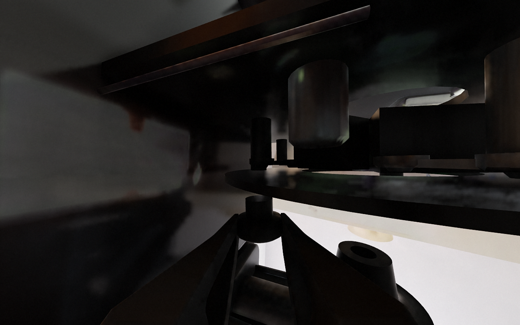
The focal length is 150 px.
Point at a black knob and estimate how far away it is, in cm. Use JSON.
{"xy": [255, 229], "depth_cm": 9.1}
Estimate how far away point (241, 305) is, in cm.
14.7
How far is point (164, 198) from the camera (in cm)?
8.2
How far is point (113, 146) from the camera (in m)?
0.060
